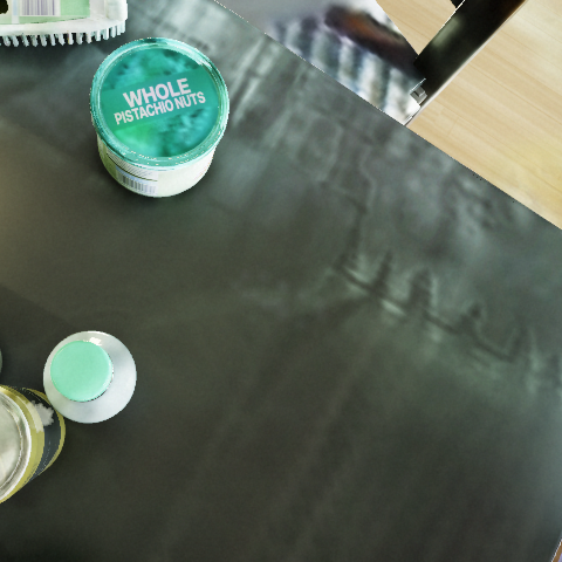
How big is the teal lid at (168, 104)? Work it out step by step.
Actual span ≈ 8.8 cm
Opposite edges: (89, 104), (229, 104)
Span in pixels = 229 − 89 = 140 px
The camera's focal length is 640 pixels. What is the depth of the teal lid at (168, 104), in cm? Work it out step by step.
Depth = focal length × actual span / span in pixels = 640 × 8.8 / 140 = 40.2 cm
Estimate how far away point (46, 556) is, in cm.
40.7
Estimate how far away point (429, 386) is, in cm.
46.2
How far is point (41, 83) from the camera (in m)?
0.464
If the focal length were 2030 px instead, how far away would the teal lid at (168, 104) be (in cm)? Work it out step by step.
Depth = focal length × actual span / span in pixels = 2030 × 8.8 / 140 = 127.6 cm
